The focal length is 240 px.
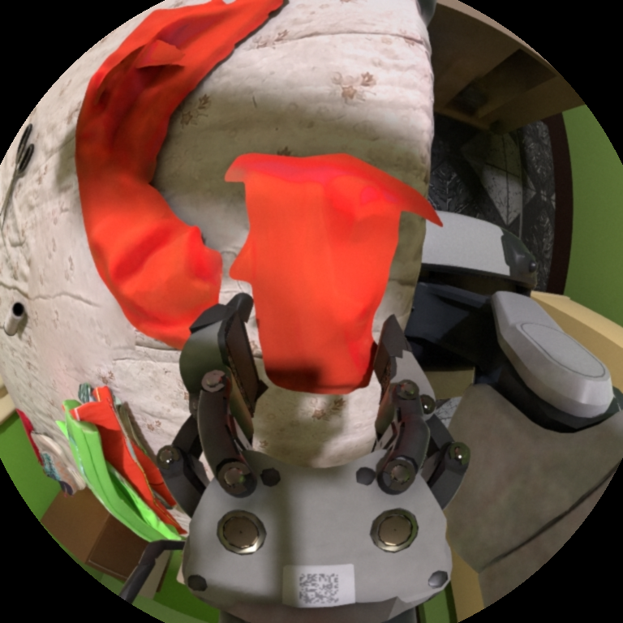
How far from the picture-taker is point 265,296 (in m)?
0.121

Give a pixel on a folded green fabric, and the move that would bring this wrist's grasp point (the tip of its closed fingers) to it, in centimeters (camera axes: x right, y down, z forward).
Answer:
(89, 439), offset (-26.4, 14.3, 3.2)

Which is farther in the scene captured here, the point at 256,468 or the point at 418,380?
the point at 418,380

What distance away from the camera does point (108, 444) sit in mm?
199

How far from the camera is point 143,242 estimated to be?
16.1cm

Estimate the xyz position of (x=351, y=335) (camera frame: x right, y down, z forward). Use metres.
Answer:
(0.020, 0.012, 0.116)

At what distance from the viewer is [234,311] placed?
0.298 ft

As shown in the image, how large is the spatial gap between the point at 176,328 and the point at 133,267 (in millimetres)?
71

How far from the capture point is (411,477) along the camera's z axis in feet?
0.153

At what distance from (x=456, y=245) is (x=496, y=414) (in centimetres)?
49.9

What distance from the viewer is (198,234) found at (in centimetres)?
17.6

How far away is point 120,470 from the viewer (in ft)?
0.650

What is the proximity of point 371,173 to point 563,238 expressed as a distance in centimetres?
170.2

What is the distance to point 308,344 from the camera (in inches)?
4.58

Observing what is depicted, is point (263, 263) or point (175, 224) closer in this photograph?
point (263, 263)

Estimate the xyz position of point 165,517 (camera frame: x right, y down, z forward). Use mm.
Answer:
(-244, 343, 233)

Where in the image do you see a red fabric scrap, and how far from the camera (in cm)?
[333,208], 10.7 cm

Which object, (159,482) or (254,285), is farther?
(159,482)
